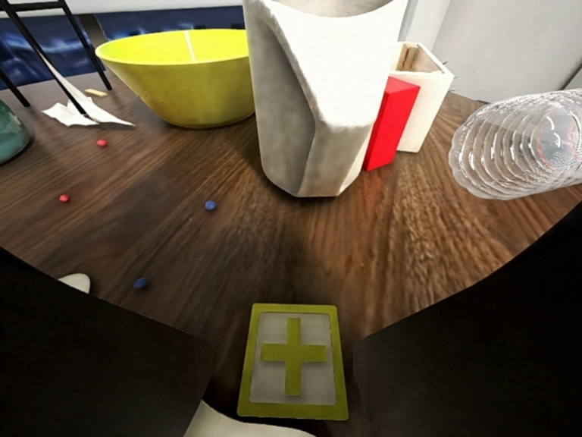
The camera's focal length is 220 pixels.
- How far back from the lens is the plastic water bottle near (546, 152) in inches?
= 4.4
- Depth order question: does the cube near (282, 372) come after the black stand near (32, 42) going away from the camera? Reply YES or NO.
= NO
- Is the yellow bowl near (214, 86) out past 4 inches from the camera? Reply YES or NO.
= YES
